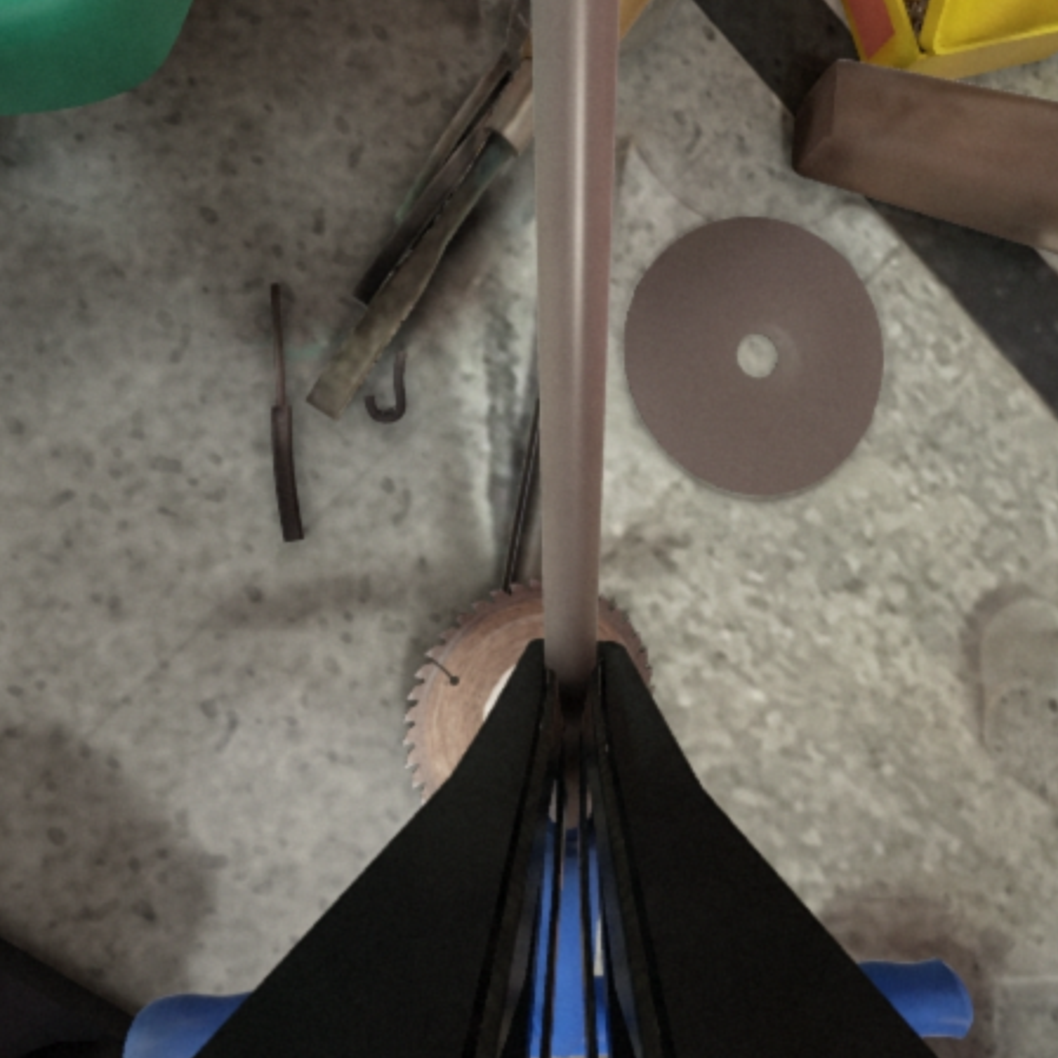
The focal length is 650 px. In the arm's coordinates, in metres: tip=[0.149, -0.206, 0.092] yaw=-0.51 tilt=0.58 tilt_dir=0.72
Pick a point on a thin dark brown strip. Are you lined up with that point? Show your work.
Thin dark brown strip: pixel (291, 512)
Spot straight below the gripper: (482, 559)
Error right in the picture ≈ -0.073 m
Error up in the picture ≈ 0.019 m
Picture right, in the arm's axes = (cos(yaw), sin(yaw)) = (cos(-0.51), sin(-0.51)) = (0.873, -0.488)
Picture up, in the arm's axes = (-sin(yaw), cos(yaw)) = (0.488, 0.873)
Move = error right * picture right + error up * picture up = -0.073 * (0.873, -0.488) + 0.019 * (0.488, 0.873) = (-0.054, 0.052) m
Target = tip + move = (0.149, -0.206) + (-0.054, 0.052) = (0.095, -0.154) m
Distance to move = sqrt((-0.054)^2 + 0.052^2) = 0.075 m
Lined up (within 0.02 m)? 0.075 >= 0.02, so no
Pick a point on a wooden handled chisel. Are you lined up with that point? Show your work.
Wooden handled chisel: pixel (392, 312)
Spot straight below the gripper: (482, 559)
Error right in the picture ≈ -0.036 m
Error up in the picture ≈ 0.095 m
Picture right, in the arm's axes = (cos(yaw), sin(yaw)) = (cos(-0.51), sin(-0.51)) = (0.873, -0.488)
Picture up, in the arm's axes = (-sin(yaw), cos(yaw)) = (0.488, 0.873)
Move = error right * picture right + error up * picture up = -0.036 * (0.873, -0.488) + 0.095 * (0.488, 0.873) = (0.015, 0.101) m
Target = tip + move = (0.149, -0.206) + (0.015, 0.101) = (0.164, -0.105) m
Distance to move = sqrt(0.015^2 + 0.101^2) = 0.102 m
Lined up (within 0.02 m)? 0.102 >= 0.02, so no
